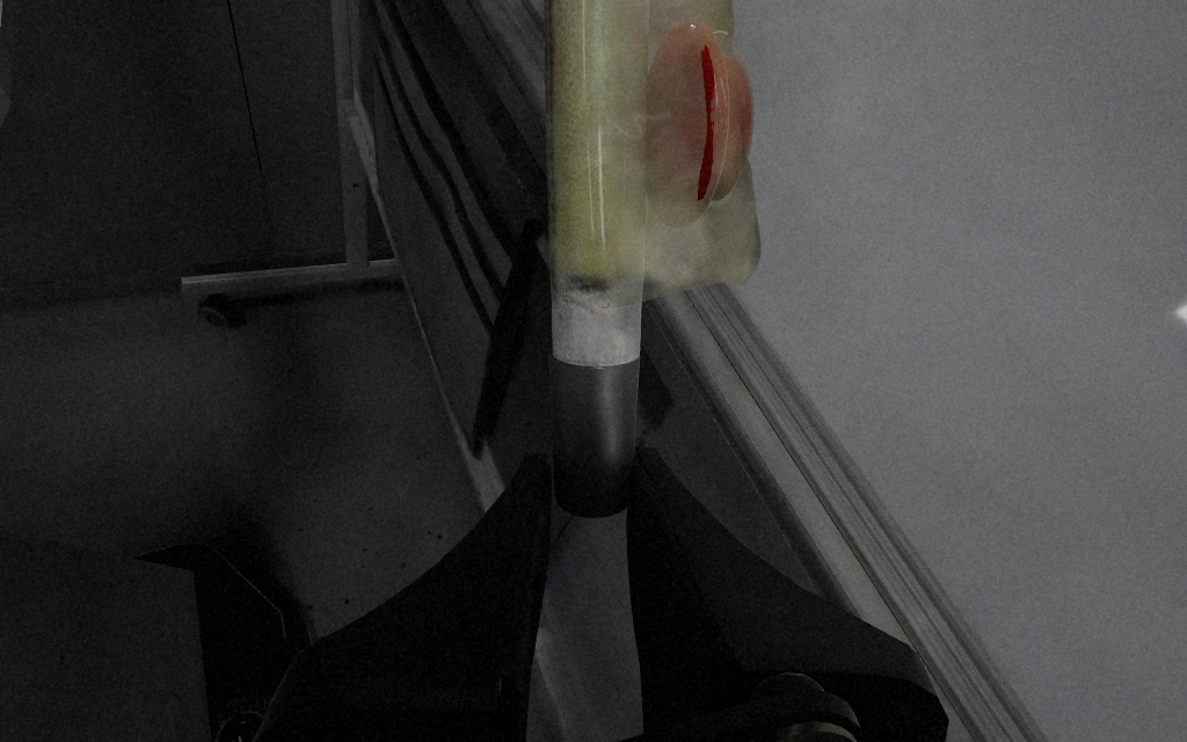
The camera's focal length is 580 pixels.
camera-to-black cylinder distance: 99 mm
true width of the black cylinder: 15 mm
